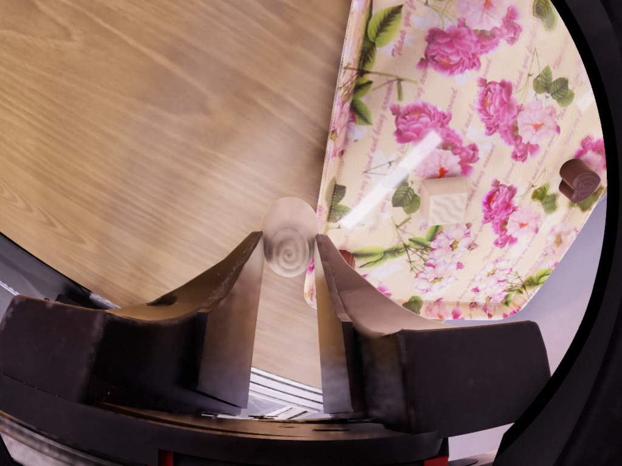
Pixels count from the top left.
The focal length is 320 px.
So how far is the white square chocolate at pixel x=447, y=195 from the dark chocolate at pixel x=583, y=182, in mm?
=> Best guess: 107 mm.
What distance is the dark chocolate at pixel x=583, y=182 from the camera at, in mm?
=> The dark chocolate at pixel x=583, y=182 sits about 162 mm away.
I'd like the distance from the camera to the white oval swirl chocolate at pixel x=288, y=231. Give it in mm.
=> Roughly 133 mm from the viewpoint.
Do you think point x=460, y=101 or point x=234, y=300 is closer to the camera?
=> Point x=234, y=300 is the nearer one.
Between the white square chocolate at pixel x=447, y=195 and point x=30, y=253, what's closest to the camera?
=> Should be the white square chocolate at pixel x=447, y=195.
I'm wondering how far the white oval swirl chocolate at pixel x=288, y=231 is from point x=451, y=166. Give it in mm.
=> Just about 116 mm.
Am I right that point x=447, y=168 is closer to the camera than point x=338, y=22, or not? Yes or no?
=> No
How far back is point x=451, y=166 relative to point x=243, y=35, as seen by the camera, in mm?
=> Roughly 40 mm farther from the camera.
